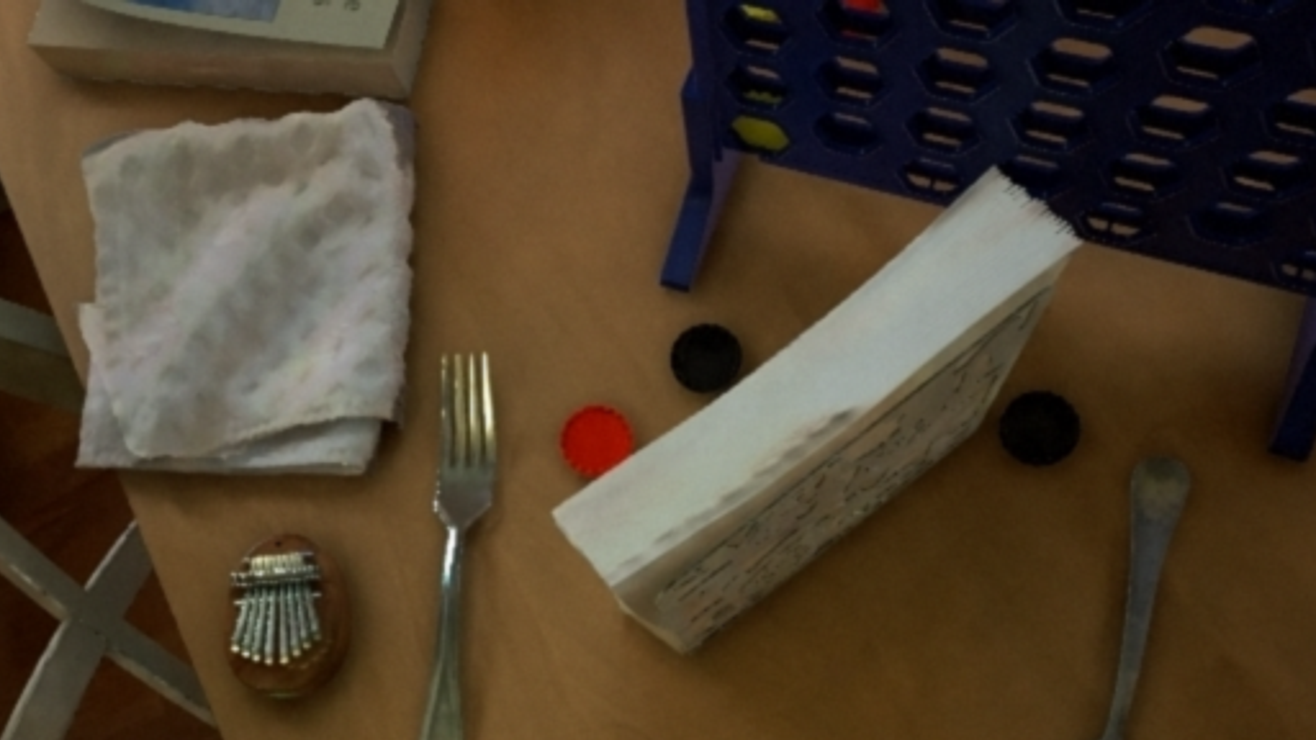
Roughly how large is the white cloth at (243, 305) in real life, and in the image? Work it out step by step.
True size ≈ 17.2 cm
Edges: (237, 475), (250, 118)
Size in pixels = √((250 - 237)² + (475 - 118)²) = 357 px
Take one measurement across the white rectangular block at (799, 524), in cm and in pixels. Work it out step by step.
True size ≈ 15.4 cm
Edges: (671, 626), (1022, 349)
Size in pixels = √((1022 - 671)² + (626 - 349)²) = 447 px
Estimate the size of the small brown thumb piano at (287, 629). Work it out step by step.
True size ≈ 7.0 cm
Edges: (287, 534), (287, 696)
Size in pixels = 696 - 534 = 162 px
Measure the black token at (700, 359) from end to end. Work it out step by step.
True size ≈ 3.1 cm
Edges: (671, 359), (742, 359)
Size in pixels = 742 - 671 = 71 px
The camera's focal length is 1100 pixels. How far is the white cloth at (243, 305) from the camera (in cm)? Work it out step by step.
Depth = focal length × true size / size in pixels = 1100 × 17.2 / 357 = 53.0 cm
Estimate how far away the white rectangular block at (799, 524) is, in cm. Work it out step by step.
Depth = focal length × true size / size in pixels = 1100 × 15.4 / 447 = 37.9 cm
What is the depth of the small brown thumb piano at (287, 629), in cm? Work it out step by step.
Depth = focal length × true size / size in pixels = 1100 × 7.0 / 162 = 47.5 cm
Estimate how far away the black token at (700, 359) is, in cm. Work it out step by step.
Depth = focal length × true size / size in pixels = 1100 × 3.1 / 71 = 48.0 cm
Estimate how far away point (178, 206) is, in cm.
51.3
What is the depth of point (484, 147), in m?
0.54
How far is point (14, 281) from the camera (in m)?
1.46
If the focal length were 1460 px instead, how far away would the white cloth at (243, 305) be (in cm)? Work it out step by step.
Depth = focal length × true size / size in pixels = 1460 × 17.2 / 357 = 70.3 cm
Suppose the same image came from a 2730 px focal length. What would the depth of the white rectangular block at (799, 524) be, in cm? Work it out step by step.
Depth = focal length × true size / size in pixels = 2730 × 15.4 / 447 = 94.1 cm
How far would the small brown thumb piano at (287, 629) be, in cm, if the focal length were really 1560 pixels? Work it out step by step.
Depth = focal length × true size / size in pixels = 1560 × 7.0 / 162 = 67.4 cm
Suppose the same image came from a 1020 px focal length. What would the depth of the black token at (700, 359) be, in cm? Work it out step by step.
Depth = focal length × true size / size in pixels = 1020 × 3.1 / 71 = 44.5 cm
